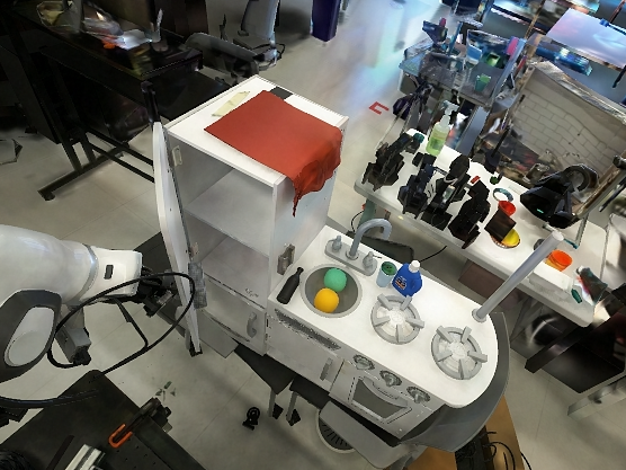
Input: camera to the red cloth at (x=306, y=160) distance pls
A: 0.71 m B: 1.02 m
Output: A
Input: How far does the cabinet door at (x=170, y=239) lie from the point of view of this shot?
A: 0.34 m B: 0.61 m C: 0.19 m D: 0.11 m
Output: B
Input: From this vantage point, how far off is the surface at (x=166, y=449)?
A: 0.51 m B: 2.46 m C: 1.46 m D: 0.86 m
Output: D
Input: what depth is the oven door at (x=378, y=406) at
A: 0.36 m B: 1.07 m C: 0.62 m
Output: B
Input: Along the viewing direction, how far away is the surface at (x=536, y=389)?
A: 3.68 m B: 16.14 m C: 1.76 m D: 7.71 m
Output: C
Input: Could you check if the surface at (x=286, y=390) is closer to the camera than 3 m?
A: Yes B: No
Output: A
Input: Guess how far the surface at (x=333, y=460) is from the lens.
A: 0.73 m B: 1.52 m C: 0.35 m
Output: B
Input: Please estimate how far the cabinet door at (x=170, y=239) lies from the red cloth at (x=306, y=160).
A: 0.28 m B: 0.14 m C: 1.09 m D: 0.55 m
Output: A
